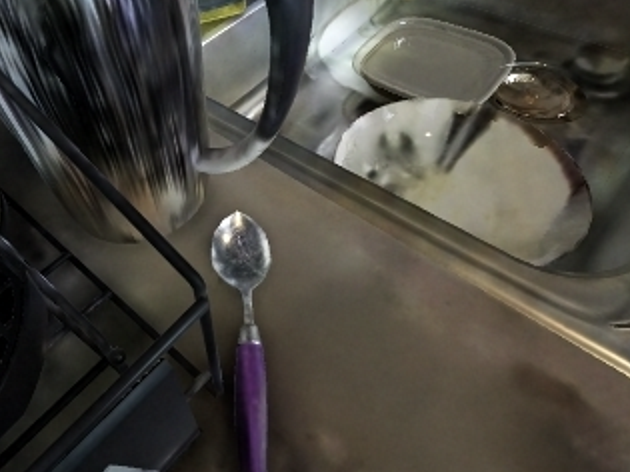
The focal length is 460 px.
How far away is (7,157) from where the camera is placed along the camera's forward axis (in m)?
0.311

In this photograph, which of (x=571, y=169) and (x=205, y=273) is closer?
(x=205, y=273)

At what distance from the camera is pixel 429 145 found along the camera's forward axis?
526mm

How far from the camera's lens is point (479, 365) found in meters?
0.260

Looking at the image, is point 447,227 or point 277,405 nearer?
point 277,405

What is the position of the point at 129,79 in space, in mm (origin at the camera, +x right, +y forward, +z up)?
(-79, 179, 66)

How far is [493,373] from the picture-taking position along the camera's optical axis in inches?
10.16

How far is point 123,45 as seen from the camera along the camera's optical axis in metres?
0.168

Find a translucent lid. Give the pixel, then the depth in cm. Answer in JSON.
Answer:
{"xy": [431, 65], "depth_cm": 58.8}

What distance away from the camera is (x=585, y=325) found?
0.919 feet

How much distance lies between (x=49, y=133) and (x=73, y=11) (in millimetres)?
48

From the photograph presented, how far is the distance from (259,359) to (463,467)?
101 mm

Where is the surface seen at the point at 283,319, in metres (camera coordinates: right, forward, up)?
(-0.021, 0.261, -0.046)

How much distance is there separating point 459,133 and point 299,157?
0.252 m

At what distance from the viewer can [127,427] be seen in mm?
136

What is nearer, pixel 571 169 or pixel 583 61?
pixel 571 169

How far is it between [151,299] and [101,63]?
0.461 ft

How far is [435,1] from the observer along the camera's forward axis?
70.7cm
